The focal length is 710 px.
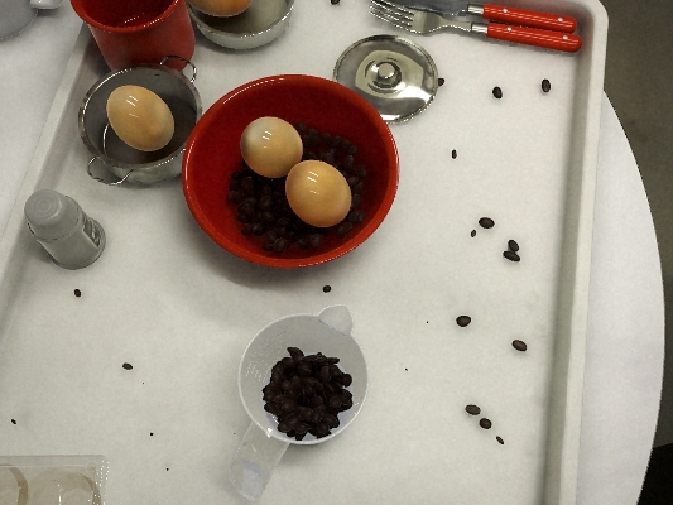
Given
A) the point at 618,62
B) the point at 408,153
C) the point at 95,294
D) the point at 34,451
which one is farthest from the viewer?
the point at 618,62

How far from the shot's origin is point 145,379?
0.529 meters

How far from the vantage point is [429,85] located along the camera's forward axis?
2.027ft

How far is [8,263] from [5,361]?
0.074 m

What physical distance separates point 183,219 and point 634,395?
0.377m

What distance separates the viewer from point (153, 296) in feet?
1.812

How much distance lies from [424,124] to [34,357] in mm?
366

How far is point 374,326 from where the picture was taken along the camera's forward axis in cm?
54.4

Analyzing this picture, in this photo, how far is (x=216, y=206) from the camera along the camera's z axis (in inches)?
21.84

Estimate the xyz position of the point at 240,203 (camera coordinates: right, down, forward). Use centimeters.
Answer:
(-7.8, -4.0, 57.6)

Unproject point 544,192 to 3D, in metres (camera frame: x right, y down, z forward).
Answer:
(0.173, -0.050, 0.586)

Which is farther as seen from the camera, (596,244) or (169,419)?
(596,244)

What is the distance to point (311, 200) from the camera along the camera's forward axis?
503 millimetres

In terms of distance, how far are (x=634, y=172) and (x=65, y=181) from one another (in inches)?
18.85

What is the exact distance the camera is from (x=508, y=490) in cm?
50.1

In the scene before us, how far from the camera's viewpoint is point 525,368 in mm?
533

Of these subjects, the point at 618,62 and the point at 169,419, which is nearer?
the point at 169,419
